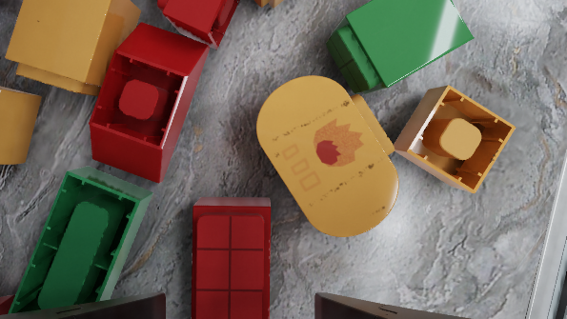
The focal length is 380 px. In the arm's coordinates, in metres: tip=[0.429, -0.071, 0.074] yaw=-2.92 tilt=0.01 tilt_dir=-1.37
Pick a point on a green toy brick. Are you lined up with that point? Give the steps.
Green toy brick: at (80, 214)
Spot straight below the gripper: (243, 274)
Offset right in the picture ~ -0.065 m
Offset up in the picture ~ 0.023 m
Picture right, in the arm's axes = (cos(yaw), sin(yaw)) = (cos(-2.92), sin(-2.92)) = (-0.976, -0.220)
Picture up, in the arm's axes = (-sin(yaw), cos(yaw)) = (0.220, -0.976)
Move = offset right * picture right + offset up * picture up = -0.065 * (-0.976, -0.220) + 0.023 * (0.220, -0.976) = (0.068, -0.008) m
New position = tip + move = (0.429, -0.071) + (0.068, -0.008) = (0.497, -0.079) m
Distance to move = sqrt(0.068**2 + (-0.008)**2) = 0.068 m
Lined up (within 0.02 m)? 0.068 >= 0.02, so no
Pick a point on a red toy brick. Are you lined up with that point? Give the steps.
Red toy brick: at (224, 253)
Spot straight below the gripper: (243, 274)
Offset right in the picture ~ -0.007 m
Offset up in the picture ~ 0.008 m
Picture right, in the arm's axes = (cos(yaw), sin(yaw)) = (cos(-2.92), sin(-2.92)) = (-0.976, -0.220)
Picture up, in the arm's axes = (-sin(yaw), cos(yaw)) = (0.220, -0.976)
Move = offset right * picture right + offset up * picture up = -0.007 * (-0.976, -0.220) + 0.008 * (0.220, -0.976) = (0.009, -0.006) m
New position = tip + move = (0.429, -0.071) + (0.009, -0.006) = (0.438, -0.077) m
Distance to move = sqrt(0.009**2 + (-0.006)**2) = 0.011 m
Lined up (within 0.02 m)? 0.011 < 0.02, so yes
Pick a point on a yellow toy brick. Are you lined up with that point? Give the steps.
Yellow toy brick: at (78, 9)
Spot straight below the gripper: (243, 274)
Offset right in the picture ~ -0.062 m
Offset up in the picture ~ 0.102 m
Picture right, in the arm's axes = (cos(yaw), sin(yaw)) = (cos(-2.92), sin(-2.92)) = (-0.976, -0.220)
Picture up, in the arm's axes = (-sin(yaw), cos(yaw)) = (0.220, -0.976)
Move = offset right * picture right + offset up * picture up = -0.062 * (-0.976, -0.220) + 0.102 * (0.220, -0.976) = (0.083, -0.086) m
New position = tip + move = (0.429, -0.071) + (0.083, -0.086) = (0.512, -0.157) m
Distance to move = sqrt(0.083**2 + (-0.086)**2) = 0.120 m
Lined up (within 0.02 m)? 0.120 >= 0.02, so no
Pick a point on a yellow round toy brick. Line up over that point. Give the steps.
Yellow round toy brick: at (318, 116)
Spot straight below the gripper: (243, 274)
Offset right in the picture ~ 0.029 m
Offset up in the picture ~ 0.061 m
Picture right, in the arm's axes = (cos(yaw), sin(yaw)) = (cos(-2.92), sin(-2.92)) = (-0.976, -0.220)
Picture up, in the arm's axes = (-sin(yaw), cos(yaw)) = (0.220, -0.976)
Move = offset right * picture right + offset up * picture up = 0.029 * (-0.976, -0.220) + 0.061 * (0.220, -0.976) = (-0.015, -0.066) m
New position = tip + move = (0.429, -0.071) + (-0.015, -0.066) = (0.414, -0.137) m
Distance to move = sqrt((-0.015)**2 + (-0.066)**2) = 0.068 m
Lined up to begin with (within 0.02 m)? 0.068 >= 0.02, so no
